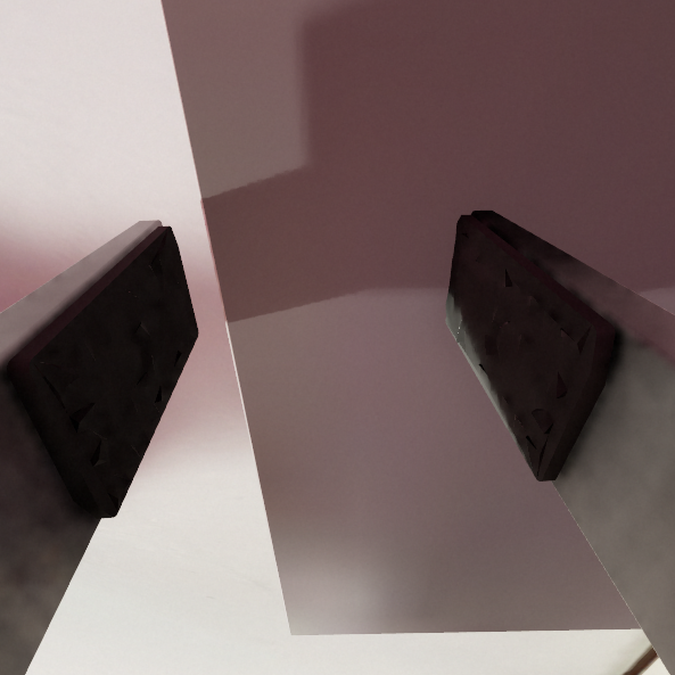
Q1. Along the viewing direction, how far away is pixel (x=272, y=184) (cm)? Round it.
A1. 7 cm

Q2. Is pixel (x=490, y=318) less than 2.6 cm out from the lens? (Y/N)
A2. N

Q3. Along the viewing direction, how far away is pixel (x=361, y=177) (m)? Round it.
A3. 0.07 m

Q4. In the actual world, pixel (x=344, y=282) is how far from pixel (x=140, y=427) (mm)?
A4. 45 mm

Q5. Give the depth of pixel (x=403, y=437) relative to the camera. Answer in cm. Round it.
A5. 11 cm

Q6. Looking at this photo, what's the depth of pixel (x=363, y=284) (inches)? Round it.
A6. 3 in

